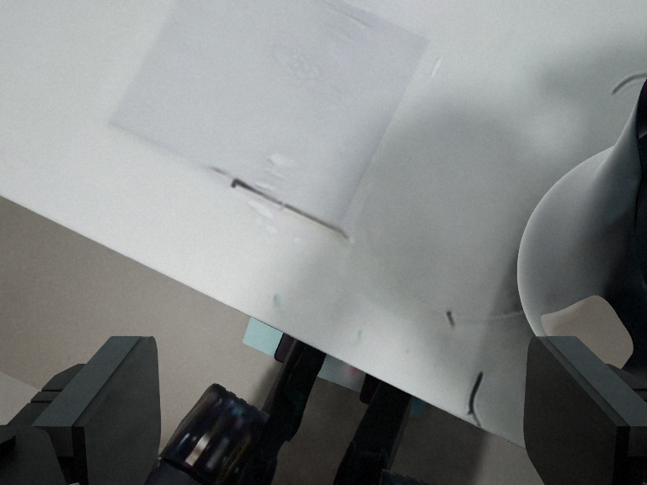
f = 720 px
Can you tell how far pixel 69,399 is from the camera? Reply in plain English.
I'd say 96 millimetres.

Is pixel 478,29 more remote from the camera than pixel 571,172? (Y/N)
Y

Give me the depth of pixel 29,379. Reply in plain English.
Depth: 1253 millimetres.

